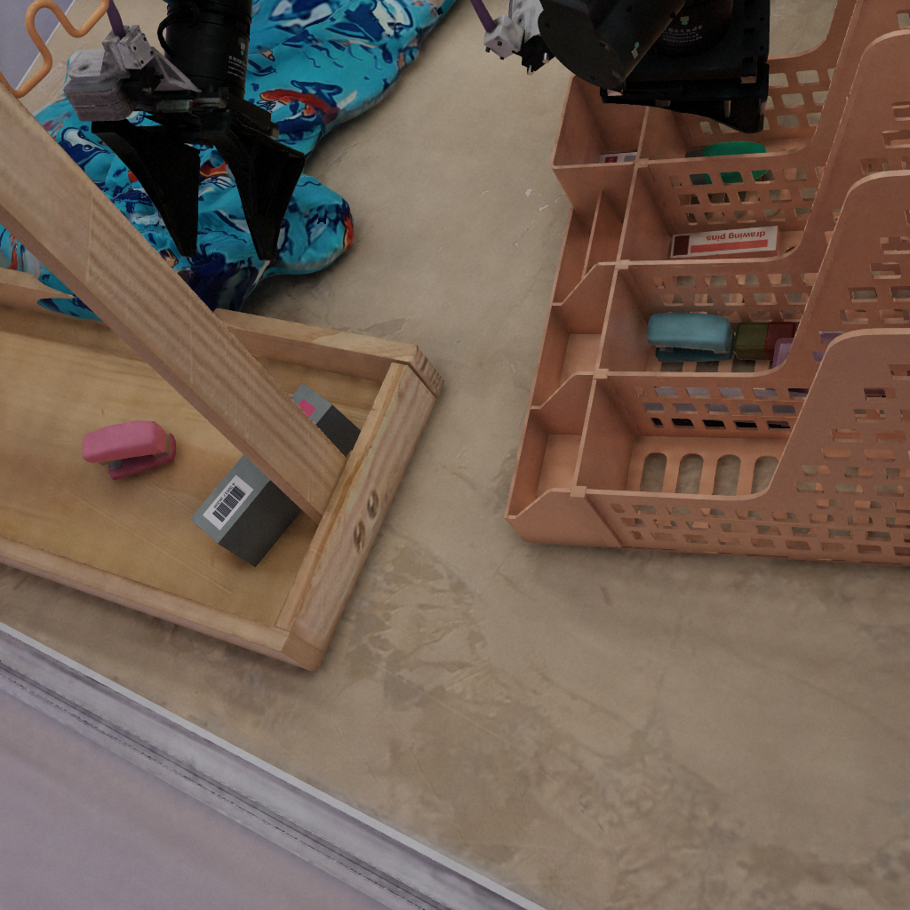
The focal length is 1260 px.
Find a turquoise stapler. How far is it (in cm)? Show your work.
Position in the image: (714, 345)
Opposite edges: (690, 312), (690, 361)
Span in the image = 361 - 312 = 49 px
Physical span ≈ 3.5 cm
Depth = focal length · physical span / span in the image = 1260 · 3.5 / 49 = 90.0 cm
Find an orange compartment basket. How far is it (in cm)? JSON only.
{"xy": [599, 419], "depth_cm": 79.7}
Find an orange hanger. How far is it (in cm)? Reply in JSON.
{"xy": [33, 6], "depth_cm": 64.8}
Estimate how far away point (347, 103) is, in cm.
107.4
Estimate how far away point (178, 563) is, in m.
0.957
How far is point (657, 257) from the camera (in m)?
0.893
